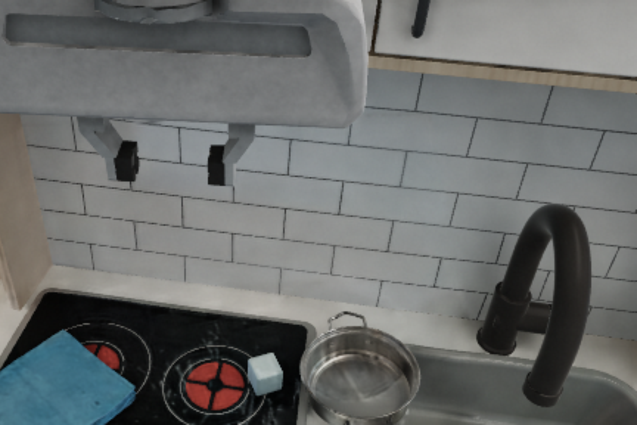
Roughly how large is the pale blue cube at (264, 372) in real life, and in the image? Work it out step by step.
Physical size ~ 3.2 cm
Edges: (260, 355), (270, 392)
Apparent size = sqrt((270 - 260)**2 + (392 - 355)**2) = 38 px
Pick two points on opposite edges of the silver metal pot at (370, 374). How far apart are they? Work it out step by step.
Physical size ~ 10.0 cm
Edges: (308, 345), (406, 410)
Apparent size = sqrt((406 - 308)**2 + (410 - 345)**2) = 118 px
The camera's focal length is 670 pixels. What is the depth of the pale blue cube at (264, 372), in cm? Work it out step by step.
Depth = focal length * physical size / apparent size = 670 * 3.2 / 38 = 56.4 cm
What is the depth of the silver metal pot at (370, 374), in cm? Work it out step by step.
Depth = focal length * physical size / apparent size = 670 * 10.0 / 118 = 56.8 cm
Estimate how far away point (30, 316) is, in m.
0.644
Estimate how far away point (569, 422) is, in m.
0.639
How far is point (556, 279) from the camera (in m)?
0.468
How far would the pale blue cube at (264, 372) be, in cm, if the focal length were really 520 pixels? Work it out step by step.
Depth = focal length * physical size / apparent size = 520 * 3.2 / 38 = 43.8 cm
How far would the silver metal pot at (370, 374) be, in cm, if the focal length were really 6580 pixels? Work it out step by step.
Depth = focal length * physical size / apparent size = 6580 * 10.0 / 118 = 557.6 cm
